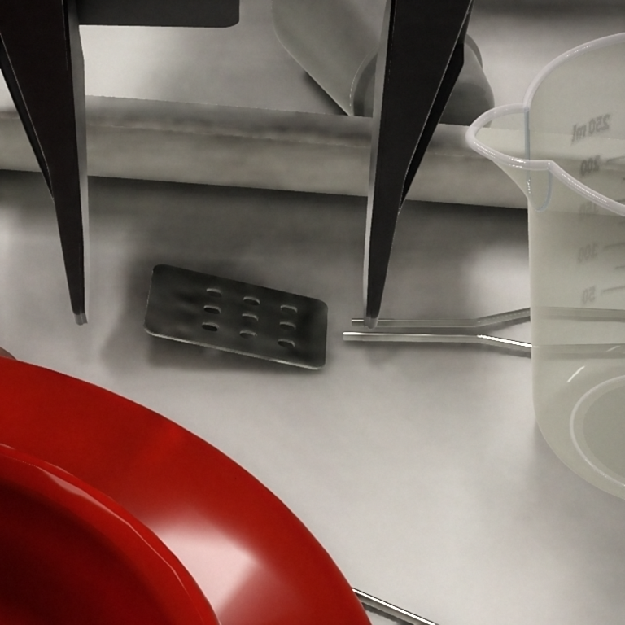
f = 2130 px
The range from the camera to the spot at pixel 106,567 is thirty-eight centimetres.
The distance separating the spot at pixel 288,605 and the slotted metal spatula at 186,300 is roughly twelve centimetres.
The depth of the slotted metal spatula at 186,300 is fifty-two centimetres.
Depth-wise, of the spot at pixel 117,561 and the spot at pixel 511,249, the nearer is the spot at pixel 117,561.
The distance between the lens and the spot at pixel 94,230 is fifty-six centimetres.
